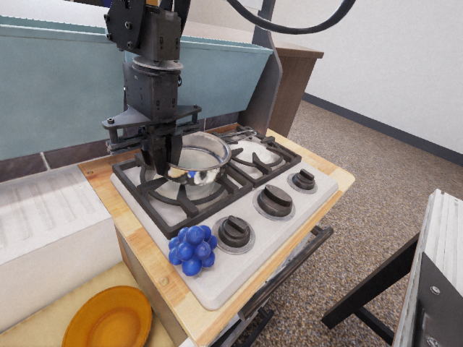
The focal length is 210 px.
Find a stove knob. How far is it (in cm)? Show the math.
Position in the image: (275, 196)
Edges: (260, 192), (290, 212)
Size in the image = √((290 − 260)² + (212 − 192)²) = 36 px
Actual size ≈ 4.5 cm
Depth = focal length × actual size / size in the image = 210 × 4.5 / 36 = 26.2 cm
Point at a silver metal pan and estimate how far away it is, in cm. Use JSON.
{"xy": [194, 162], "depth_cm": 28.4}
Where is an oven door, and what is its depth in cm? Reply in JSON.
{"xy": [253, 335], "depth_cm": 50.2}
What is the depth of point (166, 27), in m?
0.154
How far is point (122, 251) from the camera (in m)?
0.266
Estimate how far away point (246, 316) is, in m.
0.237
